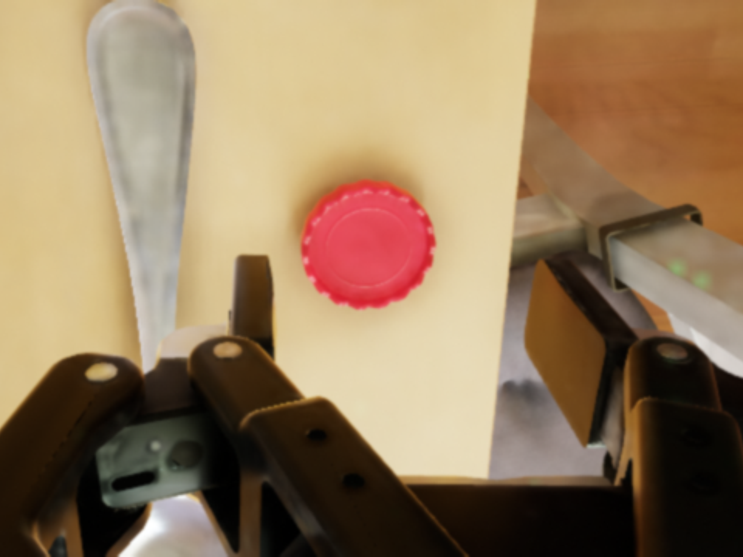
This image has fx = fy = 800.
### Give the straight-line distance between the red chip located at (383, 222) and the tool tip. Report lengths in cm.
about 2.3 centimeters

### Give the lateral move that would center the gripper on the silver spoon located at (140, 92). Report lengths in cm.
5.5 centimeters to the left

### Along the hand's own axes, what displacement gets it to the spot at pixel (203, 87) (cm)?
4.1 centimeters to the left, 3.8 centimeters up, 2.5 centimeters forward

